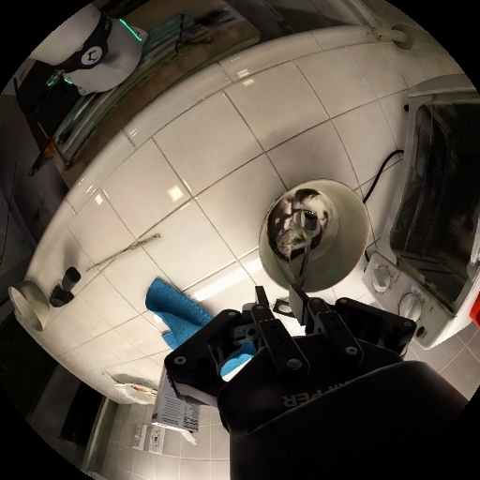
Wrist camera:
the black handled utensil ahead of fingertips along the tool axis (inches): 2.8
the spoon at pixel column 309, row 219 left/right of gripper: right
the black handled utensil left-right relation to gripper: left
approach-axis distance from the jaw tips to the spoon at pixel column 309, row 219 (inches): 3.9
